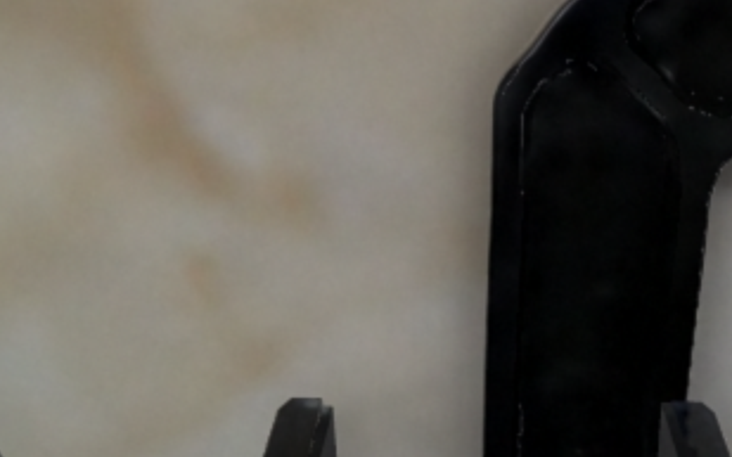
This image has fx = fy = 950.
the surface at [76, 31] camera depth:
21.2 cm
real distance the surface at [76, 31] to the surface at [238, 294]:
6.7 cm
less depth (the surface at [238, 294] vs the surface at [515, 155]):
the surface at [515, 155]
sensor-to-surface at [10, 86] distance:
21.8 cm
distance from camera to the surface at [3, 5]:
21.2 cm
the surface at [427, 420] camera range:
23.5 cm
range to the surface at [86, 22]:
21.2 cm
